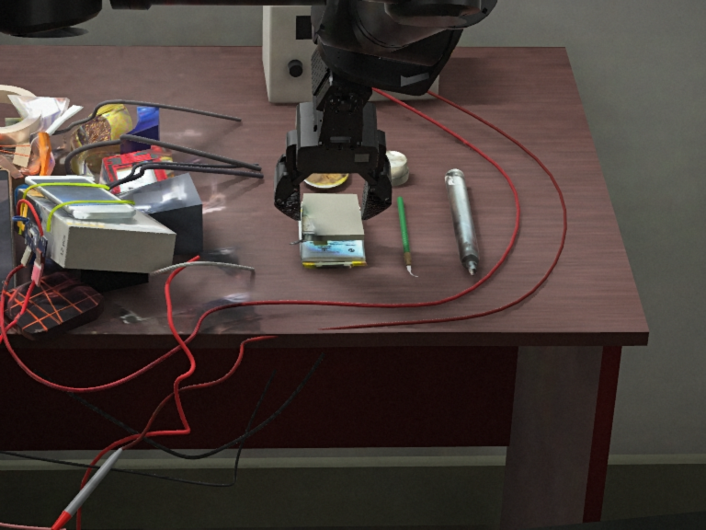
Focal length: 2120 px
The silver cylindrical rod at [458, 190] lies at a distance from the red cable at [417, 305] of about 20 centimetres.
The straight-line distance between the surface at [227, 1] and the pale grey slab at [324, 212] is 62 centimetres.
Weighing the surface at [227, 1] against the red cable at [417, 305] for camera distance, the nearer is the surface at [227, 1].
The direct distance between the surface at [36, 436] and the surface at [106, 420] works out to 10 centimetres.
The surface at [279, 362] and the dark grey cable at [194, 153] sit about 59 centimetres from each other.
The depth at the dark grey cable at [194, 153] is 230 centimetres.
